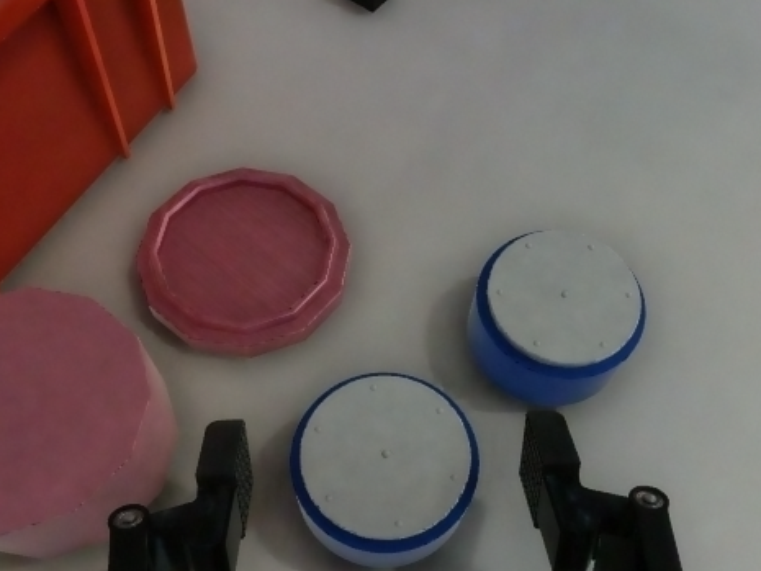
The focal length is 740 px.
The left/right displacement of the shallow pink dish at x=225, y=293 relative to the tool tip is 1.6 in to the left.
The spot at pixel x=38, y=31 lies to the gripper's left.
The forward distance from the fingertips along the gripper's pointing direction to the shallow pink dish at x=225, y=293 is 2.3 in.
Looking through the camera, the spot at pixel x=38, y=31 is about 6.9 in away.
